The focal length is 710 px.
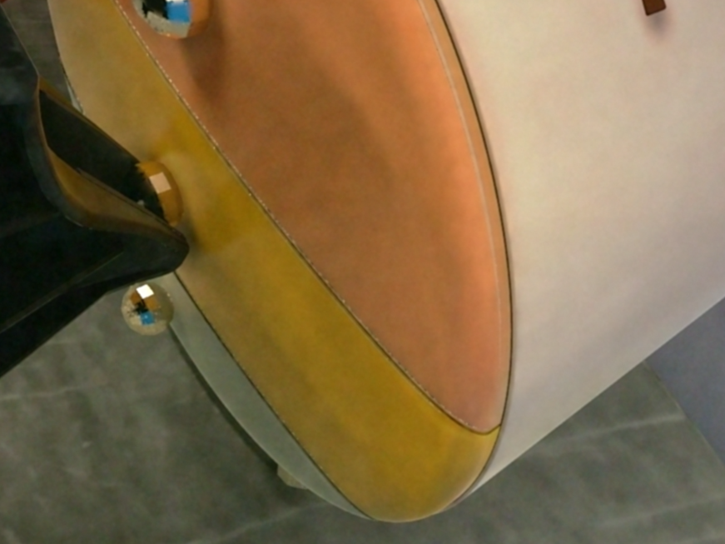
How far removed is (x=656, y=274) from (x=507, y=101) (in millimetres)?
70

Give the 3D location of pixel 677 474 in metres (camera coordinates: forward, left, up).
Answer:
(0.373, -0.165, -0.106)

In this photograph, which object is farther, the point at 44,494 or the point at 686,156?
the point at 44,494

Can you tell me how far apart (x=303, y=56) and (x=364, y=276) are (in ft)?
0.153

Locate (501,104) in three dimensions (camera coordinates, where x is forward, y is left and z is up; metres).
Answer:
(0.127, -0.025, 0.030)

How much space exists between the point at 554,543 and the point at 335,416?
7.60 inches

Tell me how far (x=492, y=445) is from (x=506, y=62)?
85 millimetres

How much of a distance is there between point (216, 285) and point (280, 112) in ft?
0.271

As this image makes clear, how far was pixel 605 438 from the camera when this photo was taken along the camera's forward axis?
1.221ft

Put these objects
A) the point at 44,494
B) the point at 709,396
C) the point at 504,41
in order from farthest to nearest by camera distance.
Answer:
the point at 709,396 > the point at 44,494 > the point at 504,41

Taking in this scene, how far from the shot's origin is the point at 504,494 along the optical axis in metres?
0.341

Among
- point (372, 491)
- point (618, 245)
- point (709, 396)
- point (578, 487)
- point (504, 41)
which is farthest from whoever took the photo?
point (709, 396)

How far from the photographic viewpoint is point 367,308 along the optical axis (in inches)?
6.15

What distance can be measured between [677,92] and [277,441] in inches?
6.59

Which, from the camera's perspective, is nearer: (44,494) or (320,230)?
(320,230)

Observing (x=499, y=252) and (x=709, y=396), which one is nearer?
(x=499, y=252)

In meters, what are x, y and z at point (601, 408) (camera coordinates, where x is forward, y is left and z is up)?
(0.381, -0.128, -0.073)

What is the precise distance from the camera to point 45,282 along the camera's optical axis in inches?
6.72

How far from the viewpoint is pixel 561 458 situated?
1.179 ft

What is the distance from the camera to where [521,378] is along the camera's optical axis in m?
0.149

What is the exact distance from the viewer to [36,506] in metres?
0.285

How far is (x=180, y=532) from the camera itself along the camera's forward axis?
0.967ft

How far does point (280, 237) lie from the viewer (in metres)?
0.171
